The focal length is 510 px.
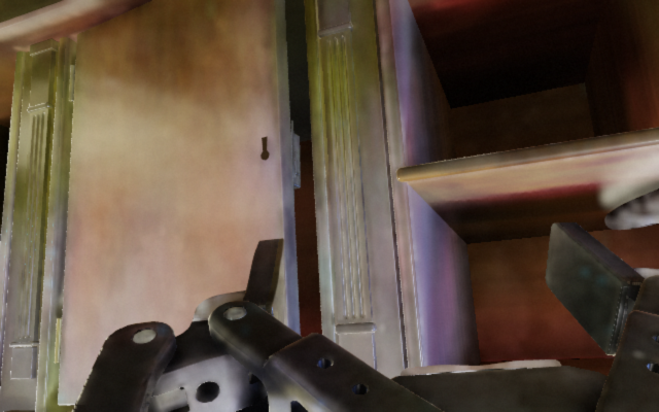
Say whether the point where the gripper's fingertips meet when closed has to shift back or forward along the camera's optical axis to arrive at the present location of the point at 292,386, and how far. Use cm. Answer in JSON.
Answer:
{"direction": "back", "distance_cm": 8.2}

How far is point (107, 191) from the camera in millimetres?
287

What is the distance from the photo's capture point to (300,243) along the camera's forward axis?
0.511 meters

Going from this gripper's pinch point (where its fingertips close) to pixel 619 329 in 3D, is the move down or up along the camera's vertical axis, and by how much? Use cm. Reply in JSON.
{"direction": "down", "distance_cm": 1.8}

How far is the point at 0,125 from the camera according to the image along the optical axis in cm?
45.4

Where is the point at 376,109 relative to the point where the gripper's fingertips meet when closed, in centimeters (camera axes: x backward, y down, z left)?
(-7.1, -5.8, 0.5)

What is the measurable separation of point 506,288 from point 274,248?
33.7cm

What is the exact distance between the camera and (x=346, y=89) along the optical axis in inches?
9.75

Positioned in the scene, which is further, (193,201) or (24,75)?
(24,75)

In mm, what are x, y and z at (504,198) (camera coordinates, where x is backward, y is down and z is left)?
(-275, -4, -94)

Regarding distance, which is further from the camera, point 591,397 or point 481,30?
point 481,30

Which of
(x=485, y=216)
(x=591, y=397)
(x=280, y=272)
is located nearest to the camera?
(x=591, y=397)

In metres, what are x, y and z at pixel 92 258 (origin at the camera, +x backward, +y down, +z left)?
(-0.283, 0.029, 0.131)

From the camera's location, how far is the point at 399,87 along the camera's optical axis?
9.63 inches

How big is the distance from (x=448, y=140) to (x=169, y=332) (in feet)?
1.151

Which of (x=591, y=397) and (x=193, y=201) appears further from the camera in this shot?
(x=193, y=201)

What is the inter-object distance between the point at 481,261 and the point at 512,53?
0.570 feet

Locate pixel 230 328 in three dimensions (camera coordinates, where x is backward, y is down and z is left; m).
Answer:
(-0.106, 0.025, 0.021)

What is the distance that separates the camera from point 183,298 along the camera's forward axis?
0.813ft

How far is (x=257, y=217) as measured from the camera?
23.5 cm

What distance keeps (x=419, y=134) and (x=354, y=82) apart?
56mm

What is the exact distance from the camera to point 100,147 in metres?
0.296

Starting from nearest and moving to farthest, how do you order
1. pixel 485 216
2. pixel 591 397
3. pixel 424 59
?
pixel 591 397 < pixel 485 216 < pixel 424 59

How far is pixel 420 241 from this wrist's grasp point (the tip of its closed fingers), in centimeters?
7.5

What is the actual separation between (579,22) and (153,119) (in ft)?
0.930

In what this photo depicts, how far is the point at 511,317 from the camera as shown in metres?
0.428

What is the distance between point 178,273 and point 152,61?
12.2 centimetres
